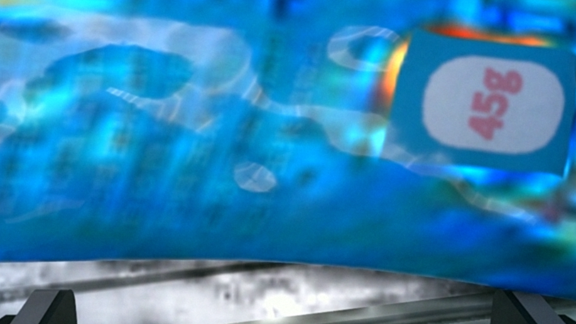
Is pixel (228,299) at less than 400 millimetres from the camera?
yes
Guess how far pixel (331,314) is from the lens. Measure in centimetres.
approximately 16.5 centimetres
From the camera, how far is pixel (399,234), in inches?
approximately 4.6 inches
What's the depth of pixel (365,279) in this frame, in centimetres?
approximately 16.7 centimetres
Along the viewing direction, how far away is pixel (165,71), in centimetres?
approximately 11.0 centimetres
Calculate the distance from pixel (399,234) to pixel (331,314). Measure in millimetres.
approximately 55 millimetres
